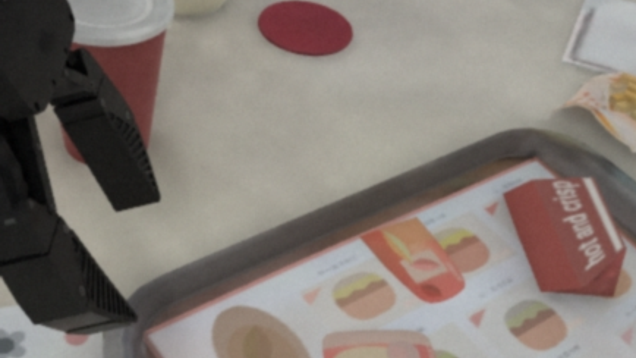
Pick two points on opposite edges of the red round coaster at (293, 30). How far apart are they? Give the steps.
Physical size: about 8.9 cm
Edge pixels: (258, 22), (353, 34)
Size in the image = sqrt((353 - 258)^2 + (34 - 22)^2) = 96 px
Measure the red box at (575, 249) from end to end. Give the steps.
Physical size: about 9.3 cm
Edge pixels: (546, 179), (594, 296)
Size in the image = sqrt((594 - 546)^2 + (296 - 179)^2) = 126 px
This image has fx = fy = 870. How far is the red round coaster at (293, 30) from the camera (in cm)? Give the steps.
Depth = focal length * physical size / size in the image = 870 * 8.9 / 96 = 80.7 cm
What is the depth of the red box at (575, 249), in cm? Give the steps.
Depth = focal length * physical size / size in the image = 870 * 9.3 / 126 = 64.2 cm
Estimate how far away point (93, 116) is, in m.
0.45
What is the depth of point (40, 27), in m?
0.37
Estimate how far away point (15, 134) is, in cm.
37.0
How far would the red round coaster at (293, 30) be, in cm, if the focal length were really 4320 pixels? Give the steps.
Depth = focal length * physical size / size in the image = 4320 * 8.9 / 96 = 400.5 cm
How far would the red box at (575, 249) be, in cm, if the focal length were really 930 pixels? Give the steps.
Depth = focal length * physical size / size in the image = 930 * 9.3 / 126 = 68.6 cm
